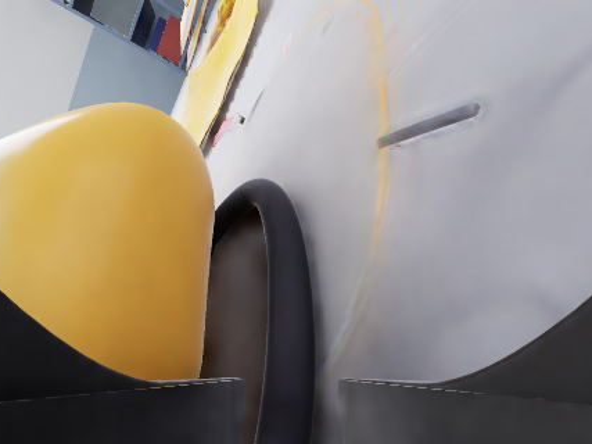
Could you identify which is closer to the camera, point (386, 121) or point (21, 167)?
point (21, 167)

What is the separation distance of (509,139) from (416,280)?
48 millimetres

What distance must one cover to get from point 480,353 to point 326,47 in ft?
0.716

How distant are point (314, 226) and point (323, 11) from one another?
20.4cm

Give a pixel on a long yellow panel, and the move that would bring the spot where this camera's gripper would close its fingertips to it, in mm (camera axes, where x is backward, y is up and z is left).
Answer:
(225,54), offset (-499, 385, 139)

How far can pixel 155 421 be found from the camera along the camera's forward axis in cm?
3.6

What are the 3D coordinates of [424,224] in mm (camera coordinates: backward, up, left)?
(-100, -1, -43)

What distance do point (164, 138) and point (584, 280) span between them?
0.133m

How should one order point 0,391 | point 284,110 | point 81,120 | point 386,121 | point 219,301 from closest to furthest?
point 0,391, point 81,120, point 386,121, point 219,301, point 284,110

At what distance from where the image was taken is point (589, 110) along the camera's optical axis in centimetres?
7.3

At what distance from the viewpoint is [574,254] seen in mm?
66

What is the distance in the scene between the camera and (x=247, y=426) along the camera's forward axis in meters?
0.146

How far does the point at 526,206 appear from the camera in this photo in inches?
3.04

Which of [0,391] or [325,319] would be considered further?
[325,319]

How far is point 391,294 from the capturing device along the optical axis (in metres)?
0.102

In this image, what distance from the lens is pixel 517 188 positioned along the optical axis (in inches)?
3.16

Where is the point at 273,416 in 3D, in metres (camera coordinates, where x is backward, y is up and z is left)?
(-0.102, -0.066, 0.008)

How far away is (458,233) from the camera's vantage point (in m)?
0.090
